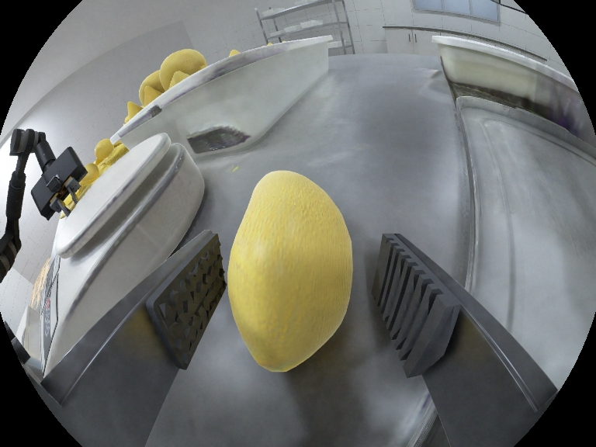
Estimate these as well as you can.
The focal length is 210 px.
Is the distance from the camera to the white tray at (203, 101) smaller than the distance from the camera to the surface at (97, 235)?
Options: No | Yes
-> No
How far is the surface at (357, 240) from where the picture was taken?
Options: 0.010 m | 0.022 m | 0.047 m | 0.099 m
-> 0.099 m
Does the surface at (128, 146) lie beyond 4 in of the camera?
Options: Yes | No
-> Yes
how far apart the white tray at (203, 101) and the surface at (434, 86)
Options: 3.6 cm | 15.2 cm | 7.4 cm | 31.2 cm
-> 31.2 cm
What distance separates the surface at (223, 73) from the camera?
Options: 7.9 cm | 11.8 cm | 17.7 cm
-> 11.8 cm
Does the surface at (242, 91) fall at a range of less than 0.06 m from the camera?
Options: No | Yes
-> No
